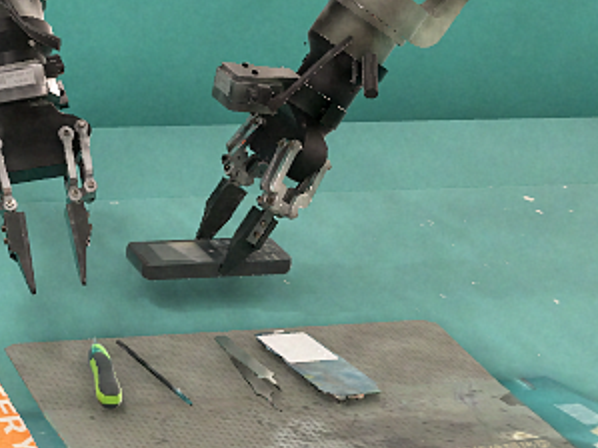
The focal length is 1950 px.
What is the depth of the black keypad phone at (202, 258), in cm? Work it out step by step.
Real size: about 12.9 cm
Endpoints: (128, 261), (289, 255)
Size in pixels = sqrt((289 - 128)^2 + (261 - 255)^2) = 161 px
Distance from the camera = focal length * real size / size in pixels = 1950 * 12.9 / 161 = 156.2 cm
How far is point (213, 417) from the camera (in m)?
1.357
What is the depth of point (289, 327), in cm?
151.7
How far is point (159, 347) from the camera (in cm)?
145.8
